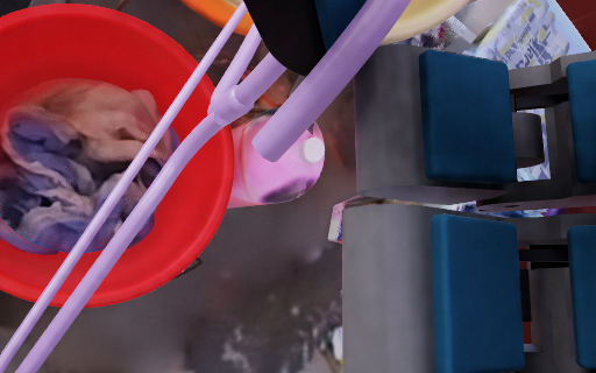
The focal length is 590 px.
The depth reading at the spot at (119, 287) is 0.66 meters.
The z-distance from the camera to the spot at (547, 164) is 1.39 meters.
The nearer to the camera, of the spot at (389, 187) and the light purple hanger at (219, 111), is the spot at (389, 187).
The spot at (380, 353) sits 0.08 meters from the camera.
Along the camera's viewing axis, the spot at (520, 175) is 1.37 meters out.
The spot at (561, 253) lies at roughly 0.10 meters from the camera.
